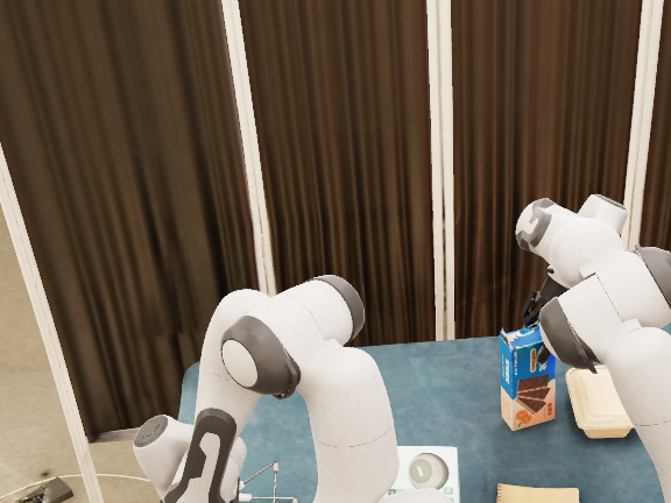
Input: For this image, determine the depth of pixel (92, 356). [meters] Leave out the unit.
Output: 2.62
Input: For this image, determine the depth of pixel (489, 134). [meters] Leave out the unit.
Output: 2.39
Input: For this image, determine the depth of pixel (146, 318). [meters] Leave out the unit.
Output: 2.60
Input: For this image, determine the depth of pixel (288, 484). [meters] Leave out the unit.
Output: 2.00
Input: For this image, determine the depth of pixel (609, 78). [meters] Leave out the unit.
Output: 2.36
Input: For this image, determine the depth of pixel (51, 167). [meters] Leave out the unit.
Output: 2.32
